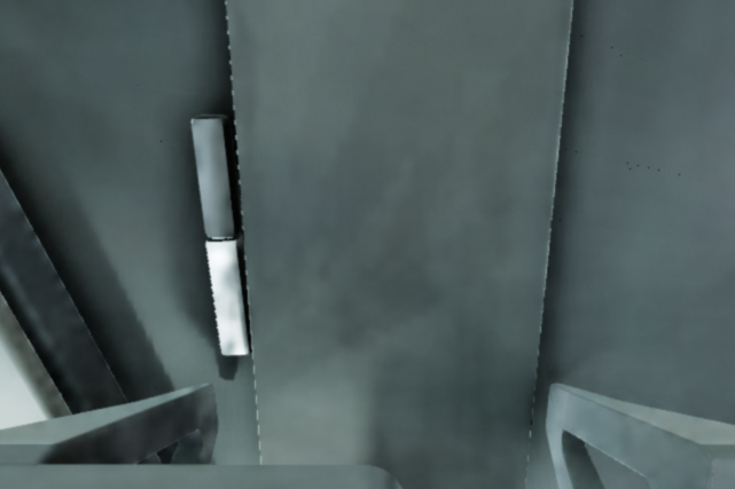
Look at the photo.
pixel (49, 255) in-plane TCP correction:
8.8cm to the left, then 3.8cm up
wrist-cam fingertip alignment to pixel (593, 352):
5.9cm to the right, then 1.1cm up
pixel (49, 255) range from camera:
16.9cm
